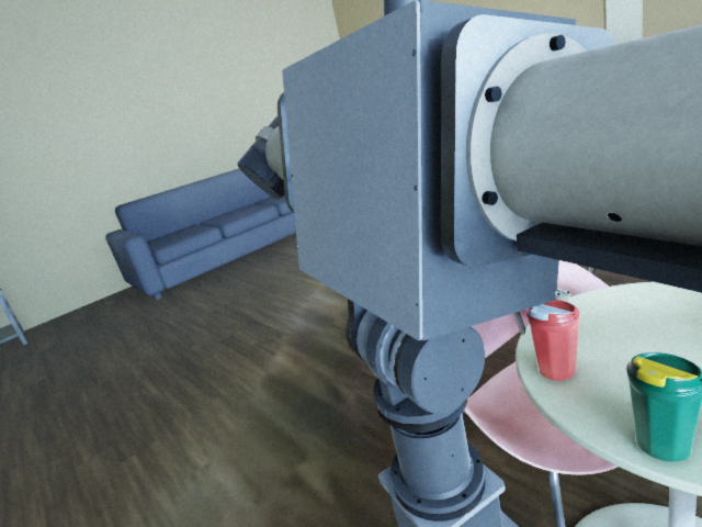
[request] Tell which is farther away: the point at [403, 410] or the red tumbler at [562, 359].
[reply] The red tumbler at [562, 359].
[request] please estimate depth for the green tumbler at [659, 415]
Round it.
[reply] Approx. 57 cm.
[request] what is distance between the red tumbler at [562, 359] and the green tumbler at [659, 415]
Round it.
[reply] Approx. 20 cm.
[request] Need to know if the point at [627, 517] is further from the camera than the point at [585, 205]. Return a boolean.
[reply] True
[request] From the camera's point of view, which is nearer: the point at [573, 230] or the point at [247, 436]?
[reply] The point at [573, 230].
